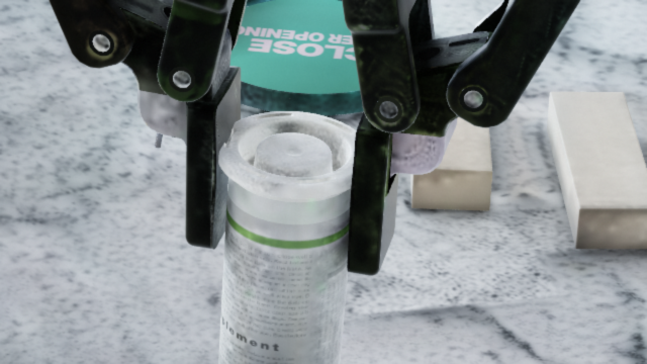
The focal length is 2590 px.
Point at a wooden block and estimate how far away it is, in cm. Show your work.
Position in the image: (617, 177)
Endpoints: (559, 179), (643, 159)
Apparent size = sqrt((643 - 559)^2 + (179 - 159)^2) = 86 px
True size ≈ 2.8 cm
Distance = focal length * true size / apparent size = 2590 * 2.8 / 86 = 84.3 cm
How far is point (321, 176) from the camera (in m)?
0.57
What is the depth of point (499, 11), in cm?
56.1
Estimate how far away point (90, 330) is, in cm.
74.9
